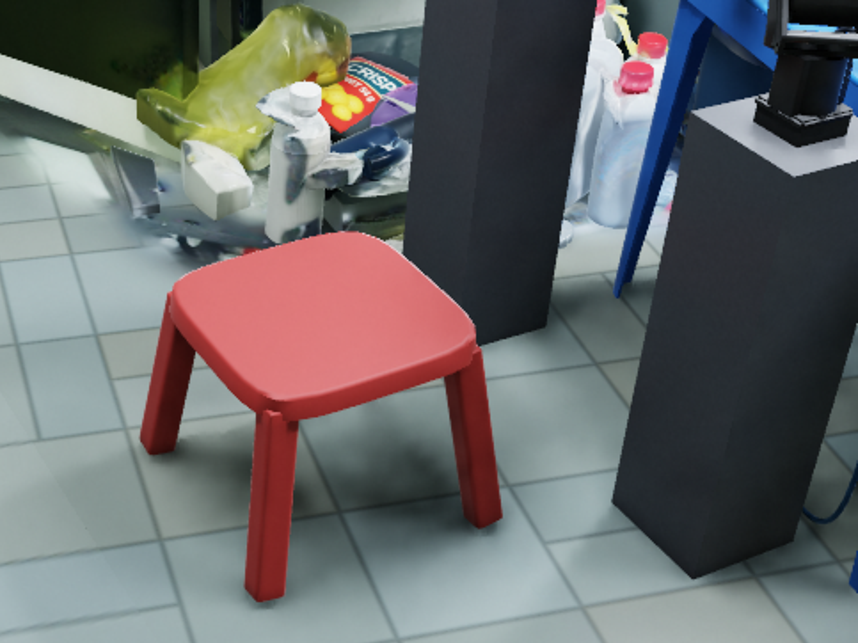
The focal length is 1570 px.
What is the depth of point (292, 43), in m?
2.314
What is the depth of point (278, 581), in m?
1.593
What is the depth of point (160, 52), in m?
2.297
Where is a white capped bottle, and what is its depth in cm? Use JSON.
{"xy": [311, 132], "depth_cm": 209.0}
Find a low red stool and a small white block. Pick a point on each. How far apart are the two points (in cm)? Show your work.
Low red stool: pixel (333, 347), depth ≈ 156.8 cm
Small white block: pixel (231, 194), depth ≈ 223.7 cm
Gap across the image ≈ 25.4 cm
Depth gap = 223.7 - 156.8 = 66.9 cm
Distance = sqrt(gap across the image^2 + depth gap^2) = sqrt(25.4^2 + 66.9^2) = 71.6 cm
